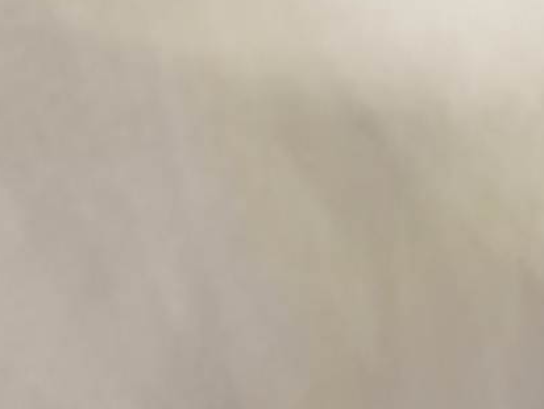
Input: depth from camera for the spot at pixel 489,343
No need to be exact. Don't use digits.
Output: eight centimetres
Input: How far does the camera sit from the spot at pixel 372,211? No need to be exact. Don't use digits.
Output: eight centimetres
Input: From the camera's point of view, which is nearer: the spot at pixel 264,103 or the spot at pixel 25,205?
Output: the spot at pixel 25,205
Input: Please tell me the depth of the spot at pixel 248,70 as seen from the camera. No need to be exact. Don't use digits.
Output: seven centimetres
